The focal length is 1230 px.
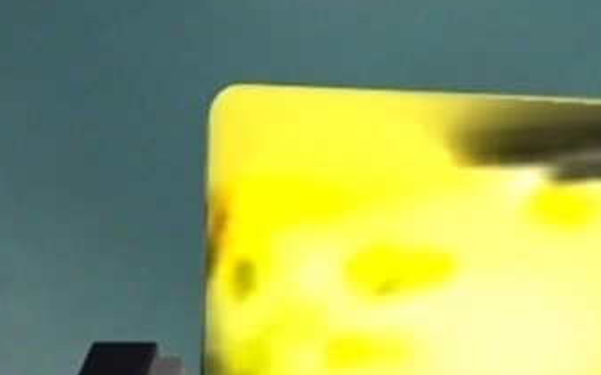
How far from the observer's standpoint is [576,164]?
0.458ft

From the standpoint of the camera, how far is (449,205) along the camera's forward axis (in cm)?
14.0

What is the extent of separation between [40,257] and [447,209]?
257 mm

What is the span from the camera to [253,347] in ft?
0.46

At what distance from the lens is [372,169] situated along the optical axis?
0.464ft

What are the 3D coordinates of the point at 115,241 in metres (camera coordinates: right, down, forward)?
(-0.057, 0.016, 0.388)

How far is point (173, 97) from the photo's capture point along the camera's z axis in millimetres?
406

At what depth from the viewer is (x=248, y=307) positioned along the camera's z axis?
140 mm

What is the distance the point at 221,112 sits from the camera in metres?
0.14

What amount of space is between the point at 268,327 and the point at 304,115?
0.03 meters

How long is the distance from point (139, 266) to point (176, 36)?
0.08 meters

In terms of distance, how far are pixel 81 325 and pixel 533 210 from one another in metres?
0.26

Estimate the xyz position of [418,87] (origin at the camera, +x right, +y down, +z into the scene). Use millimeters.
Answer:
(42, -36, 439)

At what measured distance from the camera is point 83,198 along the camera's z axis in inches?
15.27

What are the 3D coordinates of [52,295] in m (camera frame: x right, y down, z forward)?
(-0.073, 0.032, 0.377)

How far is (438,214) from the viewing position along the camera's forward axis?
0.14 m

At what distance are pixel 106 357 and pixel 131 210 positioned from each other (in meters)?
0.27
